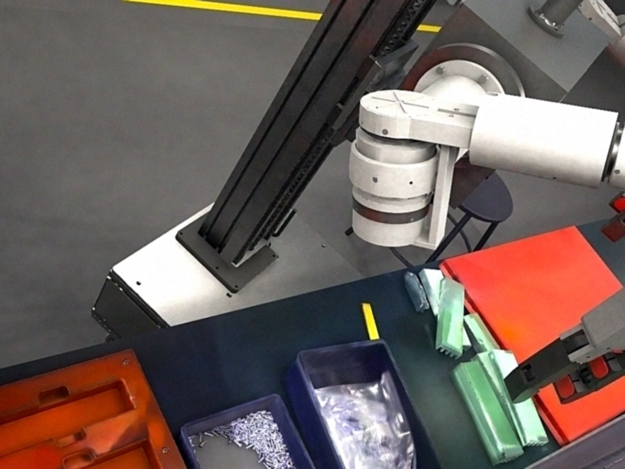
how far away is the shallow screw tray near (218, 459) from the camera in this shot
0.84 m
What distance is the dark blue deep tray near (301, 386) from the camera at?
0.91 m
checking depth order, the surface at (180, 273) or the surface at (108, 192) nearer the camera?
the surface at (180, 273)
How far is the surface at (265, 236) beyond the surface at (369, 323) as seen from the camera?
0.42 m
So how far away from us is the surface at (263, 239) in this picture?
1.53 m
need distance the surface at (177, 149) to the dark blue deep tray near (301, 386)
1.51 m
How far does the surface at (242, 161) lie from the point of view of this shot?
1.33 m
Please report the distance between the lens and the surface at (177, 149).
2.27 m
